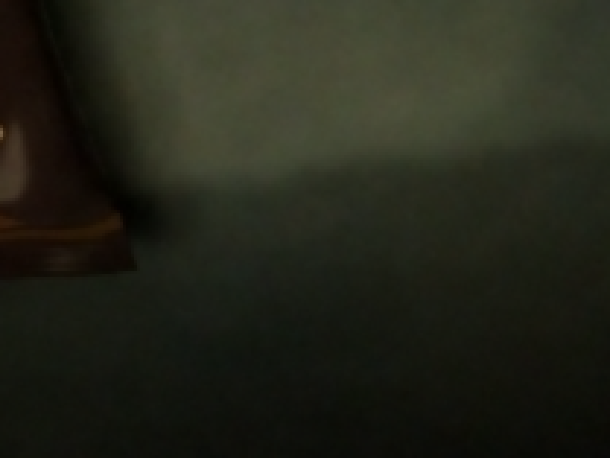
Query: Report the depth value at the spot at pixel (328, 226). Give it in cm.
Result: roughly 27.7 centimetres
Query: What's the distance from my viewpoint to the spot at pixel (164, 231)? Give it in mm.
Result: roughly 277 millimetres
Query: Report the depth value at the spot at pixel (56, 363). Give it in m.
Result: roughly 0.300 metres
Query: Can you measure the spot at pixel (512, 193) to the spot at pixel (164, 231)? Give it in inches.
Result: roughly 2.1 inches
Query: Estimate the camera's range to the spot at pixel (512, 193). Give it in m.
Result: roughly 0.273 metres
